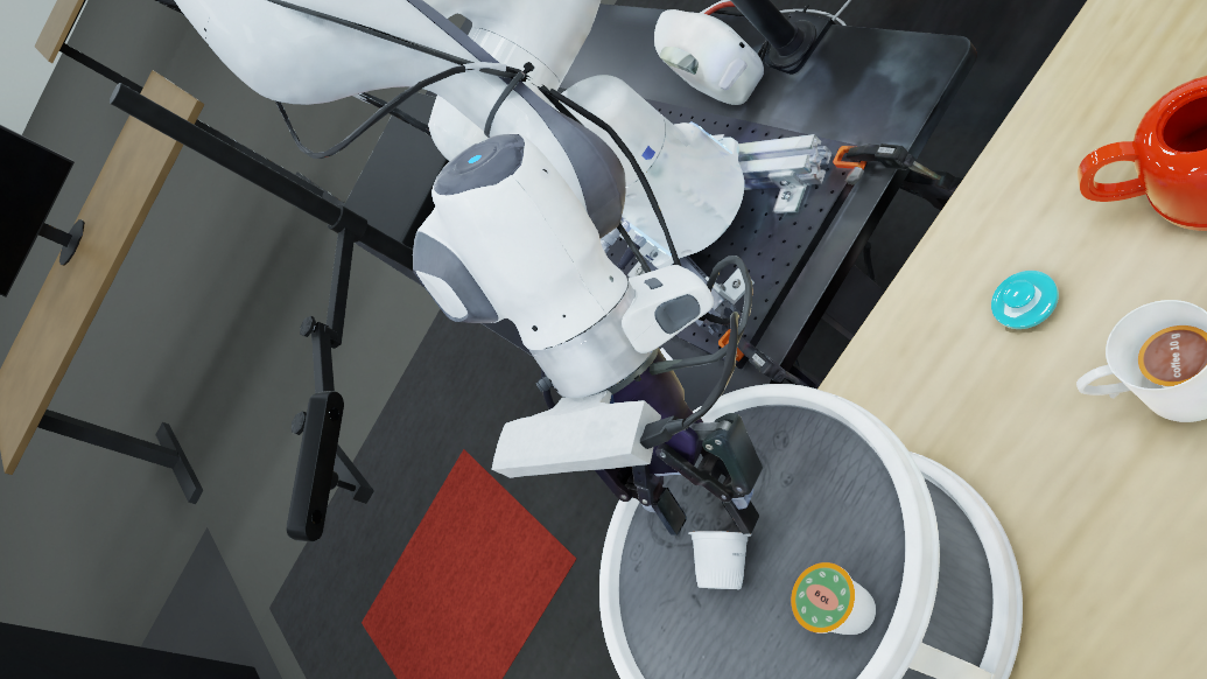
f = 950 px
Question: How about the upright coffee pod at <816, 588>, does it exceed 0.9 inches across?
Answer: Yes

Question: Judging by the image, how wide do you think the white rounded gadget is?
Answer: Approx. 4.0 inches

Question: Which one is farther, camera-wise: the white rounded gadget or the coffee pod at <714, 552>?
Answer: The white rounded gadget

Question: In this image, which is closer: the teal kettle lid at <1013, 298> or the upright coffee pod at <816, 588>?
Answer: The upright coffee pod

